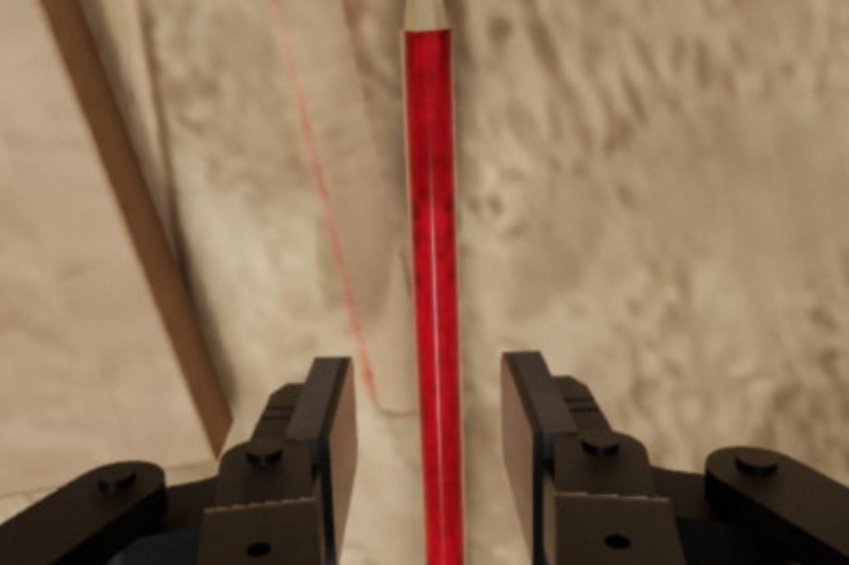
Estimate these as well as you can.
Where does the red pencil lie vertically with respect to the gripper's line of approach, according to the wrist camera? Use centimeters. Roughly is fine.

4 cm up.

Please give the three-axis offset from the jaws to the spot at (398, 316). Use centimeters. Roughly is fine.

1 cm left, 1 cm up, 3 cm forward.

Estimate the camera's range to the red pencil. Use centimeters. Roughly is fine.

16 cm.

